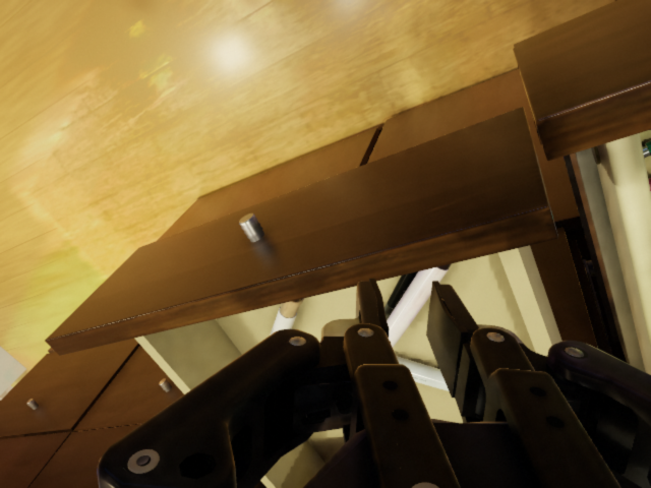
(1) From this vantage point, how far off is the spot at (61, 479)? Measure in millimetres. Reply in plain English.
Solution: Estimated at 612 mm.
(2) the depth at the spot at (271, 130)? Measure in millimetres. Reply in plain English.
Solution: I'd say 1396 mm.
(3) Depth of the spot at (549, 95) from the viewer? Measure in millimetres. Reply in plain English.
Solution: Roughly 174 mm.
(4) Q: distance between the spot at (121, 193) and the spot at (416, 389)? Measure in millimetres. Reply in plain English.
Solution: My estimate is 1801 mm.
(5) distance from camera to the spot at (358, 400)? Measure in millimetres. Reply in plain English.
Solution: It's about 95 mm away.
(6) Which is nearer in depth, the spot at (416, 389) or the spot at (121, 193)? Reply in plain English.
Solution: The spot at (416, 389), I think.
